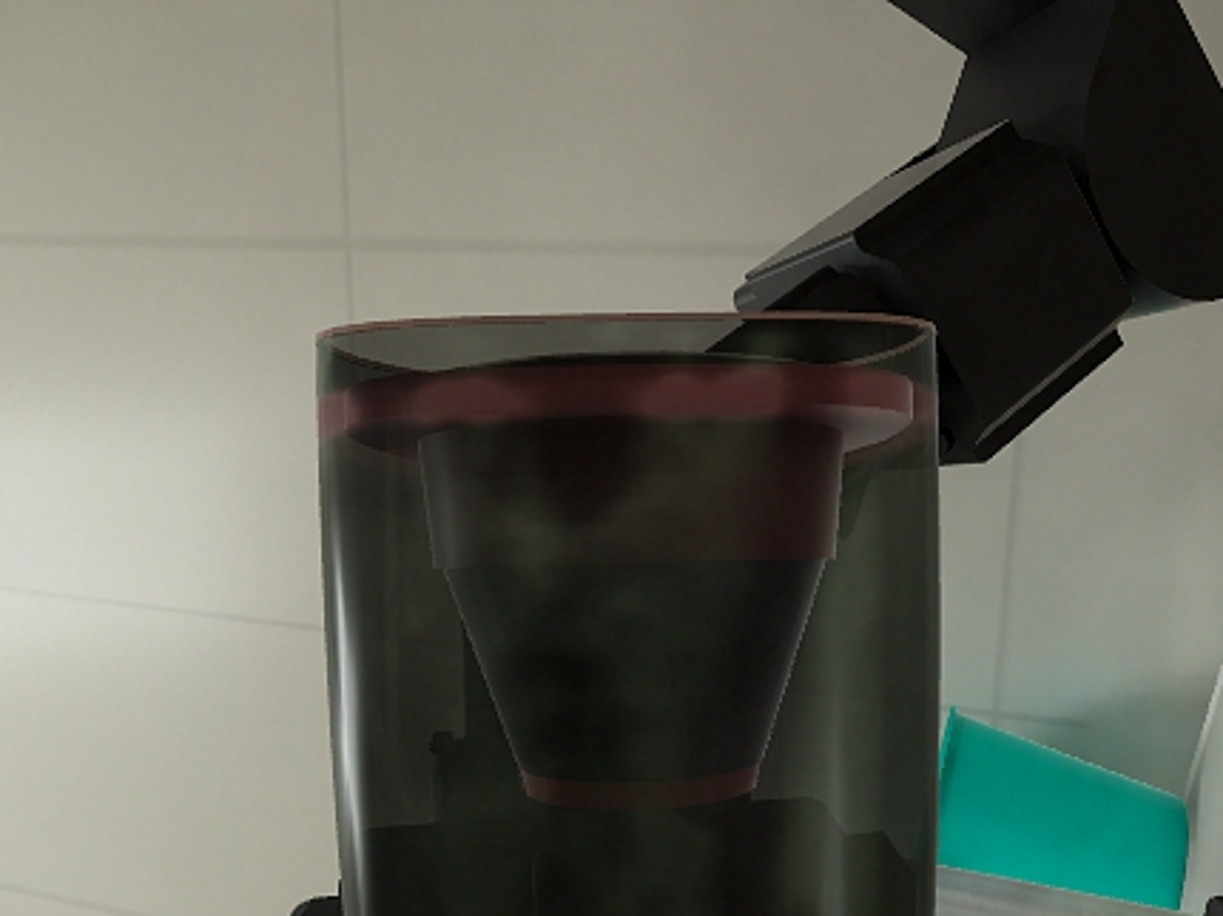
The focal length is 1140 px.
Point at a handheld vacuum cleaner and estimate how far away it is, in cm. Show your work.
Location: (709, 843)
Endpoints: (327, 701), (940, 701)
Size in the image = 940 - 327 = 613 px
Actual size ≈ 7.6 cm
Depth = focal length × actual size / size in the image = 1140 × 7.6 / 613 = 14.1 cm
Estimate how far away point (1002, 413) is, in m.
0.358
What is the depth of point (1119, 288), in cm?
37.5
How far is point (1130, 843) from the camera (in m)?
0.657
